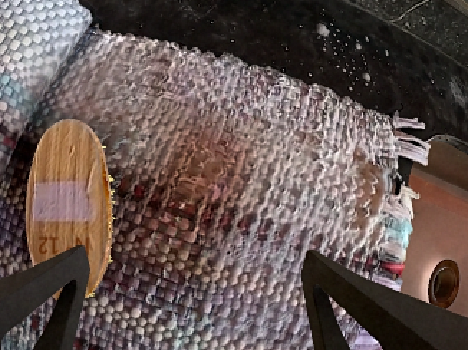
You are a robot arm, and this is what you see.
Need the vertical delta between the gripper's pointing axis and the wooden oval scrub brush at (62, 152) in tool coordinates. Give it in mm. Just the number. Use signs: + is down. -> -14
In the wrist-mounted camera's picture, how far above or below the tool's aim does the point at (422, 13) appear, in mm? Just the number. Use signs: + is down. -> -145
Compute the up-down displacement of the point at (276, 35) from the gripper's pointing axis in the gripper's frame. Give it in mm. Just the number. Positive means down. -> -94
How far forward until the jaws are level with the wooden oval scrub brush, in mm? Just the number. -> 87
